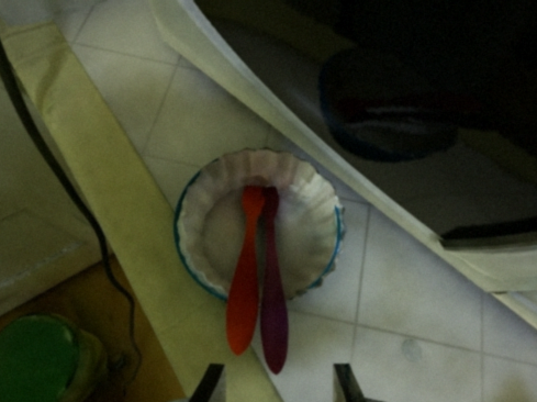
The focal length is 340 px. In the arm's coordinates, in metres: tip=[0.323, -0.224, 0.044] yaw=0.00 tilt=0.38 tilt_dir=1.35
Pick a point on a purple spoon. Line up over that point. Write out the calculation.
Purple spoon: pixel (278, 325)
Where the gripper would land: (276, 372)
Offset right in the image ≈ 0.001 m
Offset up in the image ≈ 0.026 m
Image right, in the arm's axes = (cos(yaw), sin(yaw)) = (cos(0.00), sin(0.00)) = (1.000, 0.000)
Image up, in the arm's axes = (-sin(yaw), cos(yaw)) = (0.000, 1.000)
Move = offset right × image right + offset up × image up = 0.001 × (1.000, 0.000) + 0.026 × (0.000, 1.000) = (0.001, 0.026) m
Goal = tip + move = (0.323, -0.224) + (0.001, 0.026) = (0.324, -0.198) m
Distance to move = √(0.001² + 0.026²) = 0.026 m
Lined up already (within 0.02 m)? 0.026 ≥ 0.02, so no
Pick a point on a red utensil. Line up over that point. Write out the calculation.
Red utensil: pixel (239, 333)
Where the gripper would land: (276, 372)
Offset right in the image ≈ -0.023 m
Offset up in the image ≈ 0.021 m
Image right, in the arm's axes = (cos(yaw), sin(yaw)) = (cos(0.00), sin(0.00)) = (1.000, 0.000)
Image up, in the arm's axes = (-sin(yaw), cos(yaw)) = (0.000, 1.000)
Move = offset right × image right + offset up × image up = -0.023 × (1.000, 0.000) + 0.021 × (0.000, 1.000) = (-0.023, 0.021) m
Goal = tip + move = (0.323, -0.224) + (-0.023, 0.021) = (0.300, -0.203) m
Distance to move = √((-0.023)² + 0.021²) = 0.031 m
Lined up already (within 0.02 m)? 0.031 ≥ 0.02, so no
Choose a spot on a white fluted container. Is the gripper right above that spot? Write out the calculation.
White fluted container: pixel (199, 226)
Where the gripper would land: (276, 372)
Offset right in the image ≈ -0.060 m
Offset up in the image ≈ 0.100 m
Image right, in the arm's axes = (cos(yaw), sin(yaw)) = (cos(0.00), sin(0.00)) = (1.000, 0.000)
Image up, in the arm's axes = (-sin(yaw), cos(yaw)) = (0.000, 1.000)
Move = offset right × image right + offset up × image up = -0.060 × (1.000, 0.000) + 0.100 × (0.000, 1.000) = (-0.060, 0.100) m
Goal = tip + move = (0.323, -0.224) + (-0.060, 0.100) = (0.263, -0.124) m
Distance to move = √((-0.060)² + 0.100²) = 0.117 m
Lined up (within 0.02 m)? 0.117 ≥ 0.02, so no
